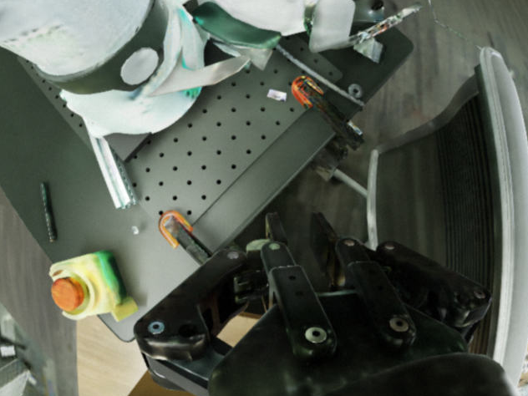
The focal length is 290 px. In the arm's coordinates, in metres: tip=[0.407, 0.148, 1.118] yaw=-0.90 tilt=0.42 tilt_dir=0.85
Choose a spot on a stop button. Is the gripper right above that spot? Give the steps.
Stop button: pixel (87, 295)
Where the gripper would land: (267, 217)
Gap right in the image ≈ -0.228 m
Gap up in the image ≈ -0.077 m
Image right, in the arm's axes = (cos(yaw), sin(yaw)) = (cos(-0.90), sin(-0.90)) = (0.622, -0.783)
Image up, in the arm's axes = (-sin(yaw), cos(yaw)) = (0.783, 0.622)
Move = gap right × image right + gap up × image up = -0.228 × (0.622, -0.783) + (-0.077) × (0.783, 0.622) = (-0.202, 0.131) m
Goal = tip + move = (0.407, 0.148) + (-0.202, 0.131) = (0.205, 0.279) m
Length of the move = √((-0.202)² + 0.131²) = 0.241 m
Lined up (within 0.02 m)? 0.241 ≥ 0.02, so no
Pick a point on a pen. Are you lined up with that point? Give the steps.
Pen: pixel (52, 235)
Where the gripper would land: (267, 217)
Gap right in the image ≈ -0.320 m
Gap up in the image ≈ -0.005 m
Image right, in the arm's axes = (cos(yaw), sin(yaw)) = (cos(-0.90), sin(-0.90)) = (0.622, -0.783)
Image up, in the arm's axes = (-sin(yaw), cos(yaw)) = (0.783, 0.622)
Move = gap right × image right + gap up × image up = -0.320 × (0.622, -0.783) + (-0.005) × (0.783, 0.622) = (-0.203, 0.247) m
Goal = tip + move = (0.407, 0.148) + (-0.203, 0.247) = (0.204, 0.395) m
Length of the move = √((-0.203)² + 0.247²) = 0.320 m
Lined up (within 0.02 m)? 0.320 ≥ 0.02, so no
